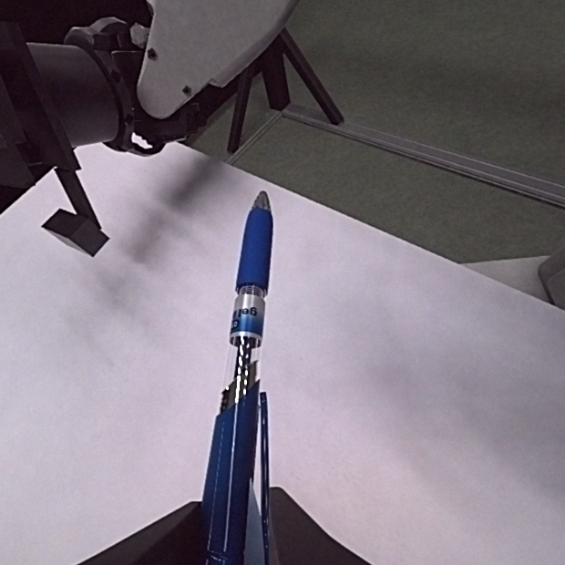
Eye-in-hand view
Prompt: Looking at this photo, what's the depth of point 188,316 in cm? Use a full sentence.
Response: In camera coordinates, point 188,316 has a depth of 23 cm.

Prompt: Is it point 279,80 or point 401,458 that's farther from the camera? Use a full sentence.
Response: Checking point 279,80 against point 401,458, the farther from the camera turns out to be point 279,80.

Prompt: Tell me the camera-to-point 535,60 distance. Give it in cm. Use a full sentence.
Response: Looking through the camera, point 535,60 is about 125 cm away.

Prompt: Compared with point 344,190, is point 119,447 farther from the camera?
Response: No

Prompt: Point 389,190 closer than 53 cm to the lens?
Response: No

